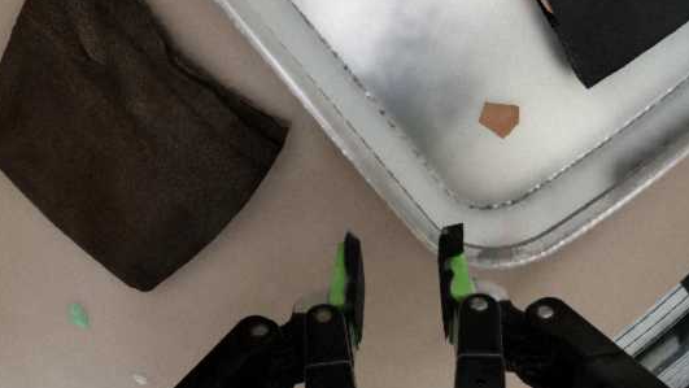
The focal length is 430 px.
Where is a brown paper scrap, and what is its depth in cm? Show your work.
Position in the image: (502, 118)
Endpoints: (496, 135), (501, 103)
Size in pixels = sqrt((501 - 496)^2 + (135 - 103)^2) = 32 px
Actual size: about 1.5 cm
Distance from the camera = focal length * actual size / size in pixels = 430 * 1.5 / 32 = 20.2 cm
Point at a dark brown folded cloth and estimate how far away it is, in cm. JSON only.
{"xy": [70, 136], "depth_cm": 19.5}
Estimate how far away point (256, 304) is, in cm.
24.3
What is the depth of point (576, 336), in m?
0.094
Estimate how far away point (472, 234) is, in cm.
19.5
